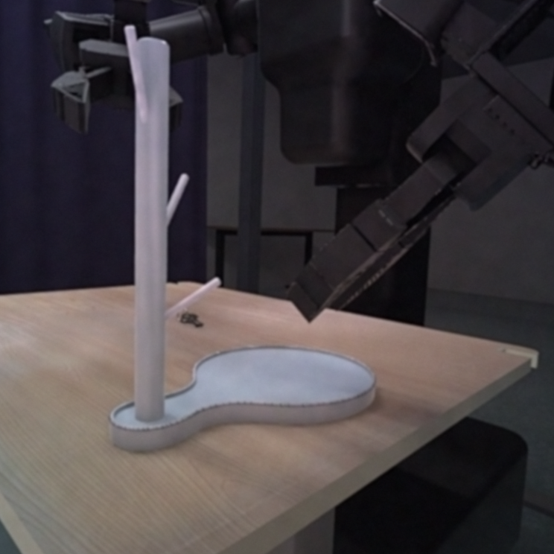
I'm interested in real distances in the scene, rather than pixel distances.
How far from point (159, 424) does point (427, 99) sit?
2.919 feet

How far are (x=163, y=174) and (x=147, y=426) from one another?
0.545 ft

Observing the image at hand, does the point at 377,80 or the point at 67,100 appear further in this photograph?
the point at 377,80

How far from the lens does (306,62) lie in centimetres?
78.5

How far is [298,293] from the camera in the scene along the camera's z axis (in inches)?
12.48

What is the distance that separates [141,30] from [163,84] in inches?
11.53

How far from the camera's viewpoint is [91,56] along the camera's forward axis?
1.565 feet

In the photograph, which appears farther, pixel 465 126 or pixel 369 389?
pixel 369 389

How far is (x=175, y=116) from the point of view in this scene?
1.440ft

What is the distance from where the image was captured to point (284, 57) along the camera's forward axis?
0.811 meters

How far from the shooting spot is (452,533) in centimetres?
72.1

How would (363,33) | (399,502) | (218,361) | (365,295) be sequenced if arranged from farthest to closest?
(365,295), (399,502), (363,33), (218,361)

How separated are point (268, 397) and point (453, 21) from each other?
289 mm

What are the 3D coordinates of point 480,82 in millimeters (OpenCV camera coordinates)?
(117, -112, 265)

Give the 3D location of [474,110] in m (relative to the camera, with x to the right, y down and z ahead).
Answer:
(0.113, -0.095, 0.263)

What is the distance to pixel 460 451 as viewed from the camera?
0.956 meters

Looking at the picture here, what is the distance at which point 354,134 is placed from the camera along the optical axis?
2.559ft

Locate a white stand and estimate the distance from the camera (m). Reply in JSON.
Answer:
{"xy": [257, 383], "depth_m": 0.404}
